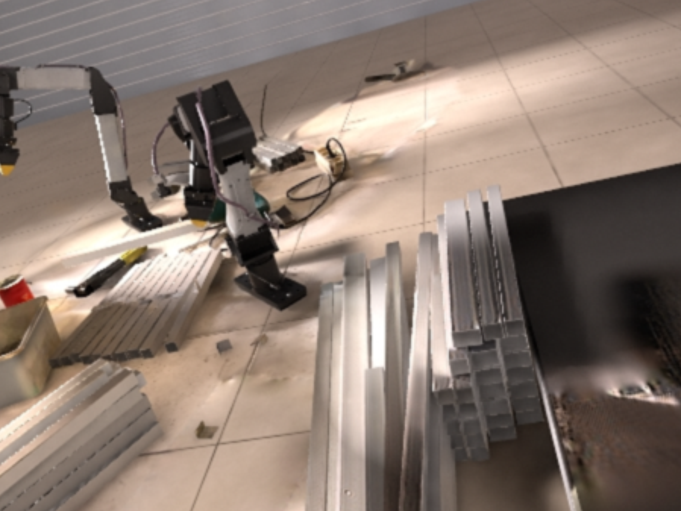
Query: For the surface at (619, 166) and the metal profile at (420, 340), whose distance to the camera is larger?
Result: The surface at (619, 166) is farther.
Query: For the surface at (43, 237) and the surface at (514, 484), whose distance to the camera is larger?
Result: The surface at (43, 237) is farther.
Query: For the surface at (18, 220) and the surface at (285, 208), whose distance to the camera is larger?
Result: The surface at (18, 220) is farther.
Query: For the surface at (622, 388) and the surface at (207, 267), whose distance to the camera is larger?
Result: The surface at (207, 267) is farther.
